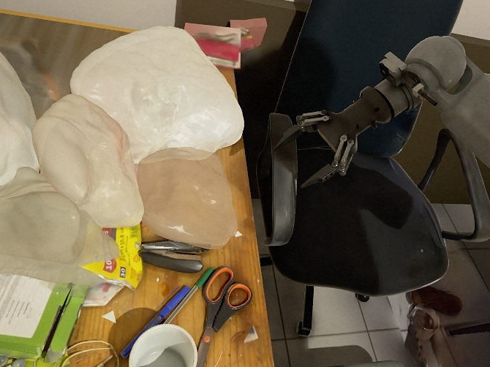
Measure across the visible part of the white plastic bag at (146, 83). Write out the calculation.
Actual size: about 28.7 cm
Edges: (112, 40), (199, 149)
Size in the image = sqrt((199 - 112)^2 + (149 - 40)^2) = 139 px
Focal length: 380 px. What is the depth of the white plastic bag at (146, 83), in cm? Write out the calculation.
Depth = focal length * actual size / size in the image = 380 * 28.7 / 139 = 78.5 cm
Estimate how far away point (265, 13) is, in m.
1.098
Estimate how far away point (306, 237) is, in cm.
106.8
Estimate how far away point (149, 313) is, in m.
0.592
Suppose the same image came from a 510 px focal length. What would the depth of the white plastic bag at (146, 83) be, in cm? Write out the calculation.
Depth = focal length * actual size / size in the image = 510 * 28.7 / 139 = 105.3 cm
